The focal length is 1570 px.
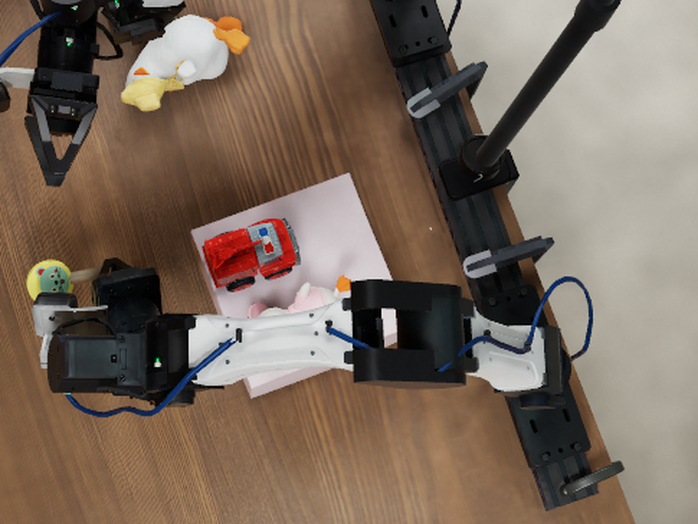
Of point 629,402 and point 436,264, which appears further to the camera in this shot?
point 629,402

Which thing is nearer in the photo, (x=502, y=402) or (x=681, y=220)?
(x=502, y=402)

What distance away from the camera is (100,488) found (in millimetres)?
1765

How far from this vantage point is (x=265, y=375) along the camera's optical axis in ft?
5.603

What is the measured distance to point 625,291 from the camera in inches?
102.79

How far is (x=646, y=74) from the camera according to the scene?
268.8 cm

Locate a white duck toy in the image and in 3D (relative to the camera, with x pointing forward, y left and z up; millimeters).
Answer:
(166, 68), at (1811, 210, 223)

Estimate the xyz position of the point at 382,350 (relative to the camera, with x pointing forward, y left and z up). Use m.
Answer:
(1.371, -0.029, -0.077)

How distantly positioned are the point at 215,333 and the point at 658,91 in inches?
56.48

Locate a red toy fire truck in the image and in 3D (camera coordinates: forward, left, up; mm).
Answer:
(269,251), at (1663, 84, 11)

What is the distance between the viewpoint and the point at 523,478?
179.8 centimetres

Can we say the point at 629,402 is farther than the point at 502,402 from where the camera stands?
Yes

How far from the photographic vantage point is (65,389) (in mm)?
1525

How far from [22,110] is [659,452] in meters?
1.244

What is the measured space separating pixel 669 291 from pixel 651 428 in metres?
0.231

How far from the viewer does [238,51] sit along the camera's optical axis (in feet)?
6.023

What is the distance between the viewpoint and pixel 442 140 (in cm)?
185.3

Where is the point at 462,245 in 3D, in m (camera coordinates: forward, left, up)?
(1.830, -0.132, 0.019)

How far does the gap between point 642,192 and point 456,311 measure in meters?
1.294
